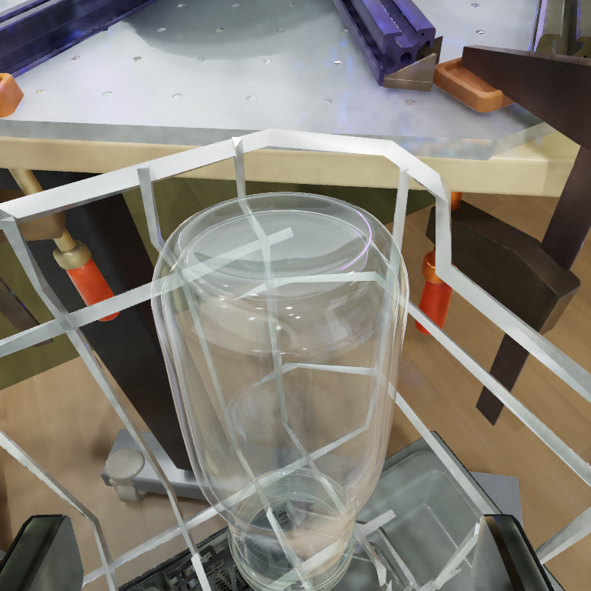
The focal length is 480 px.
(1) Depth to the point at 48,404, please. Answer in centimeters.
Solution: 97.1
(2) Checking: how far is the dishwasher rack at 401,584 from my camera right now in centimeters?
Solution: 42.0
(3) How far does the camera sit from the point at 449,499 in centimeters?
Solution: 59.8
(4) How far is the clear glass container at 269,449 from where the picture was taken in centimeters?
Solution: 13.2
(5) Which is further off, the point at 499,29 or the point at 572,333?
Solution: point at 572,333
(6) Could you check which is nearer to the camera, the point at 372,526 or the point at 125,575?
Solution: point at 372,526
(7) Length of the straight line joining the clear glass container at 269,449 and the point at 48,404 in centimeters?
Solution: 98.9
(8) how far apart the dishwasher rack at 401,584 and the point at 499,29
Answer in centimeters.
Solution: 43.0
